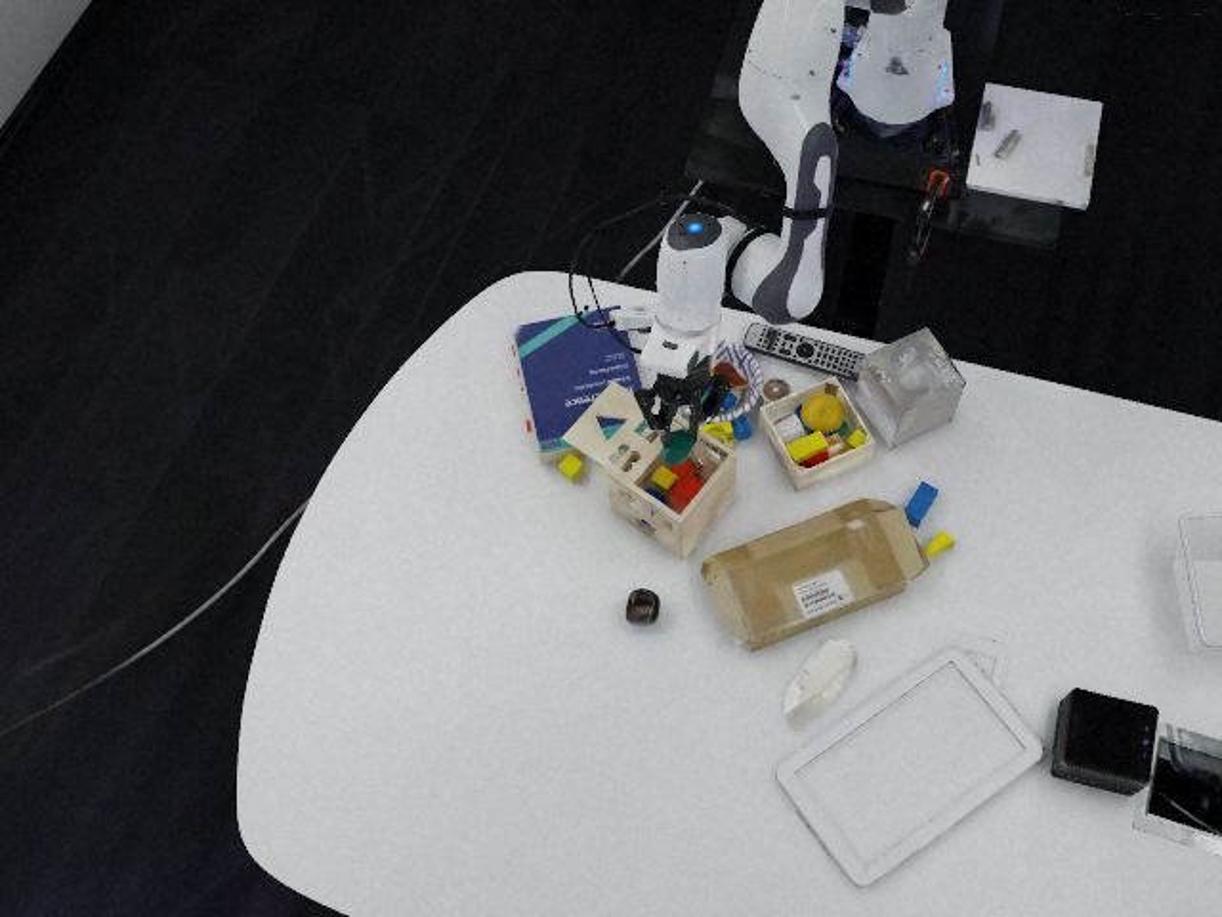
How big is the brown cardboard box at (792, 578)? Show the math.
Physical size ≈ 31.3 cm
Endpoints: (717, 609), (912, 531)
Size in pixels = sqrt((912 - 717)^2 + (609 - 531)^2) = 210 px
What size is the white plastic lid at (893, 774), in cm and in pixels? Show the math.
Physical size ≈ 34.1 cm
Endpoints: (812, 834), (1003, 695)
Size in pixels = sqrt((1003 - 812)^2 + (834 - 695)^2) = 236 px
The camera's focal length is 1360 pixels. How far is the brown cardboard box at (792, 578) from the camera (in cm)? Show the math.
Depth = focal length * physical size / size in pixels = 1360 * 31.3 / 210 = 202.7 cm
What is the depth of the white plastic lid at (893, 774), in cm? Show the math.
Depth = focal length * physical size / size in pixels = 1360 * 34.1 / 236 = 196.5 cm
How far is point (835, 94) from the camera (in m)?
2.23
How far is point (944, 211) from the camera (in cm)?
216.0
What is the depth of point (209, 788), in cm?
271.6
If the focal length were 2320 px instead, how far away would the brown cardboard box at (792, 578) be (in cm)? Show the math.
Depth = focal length * physical size / size in pixels = 2320 * 31.3 / 210 = 345.8 cm
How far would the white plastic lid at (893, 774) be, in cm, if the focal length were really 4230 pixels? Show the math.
Depth = focal length * physical size / size in pixels = 4230 * 34.1 / 236 = 611.2 cm
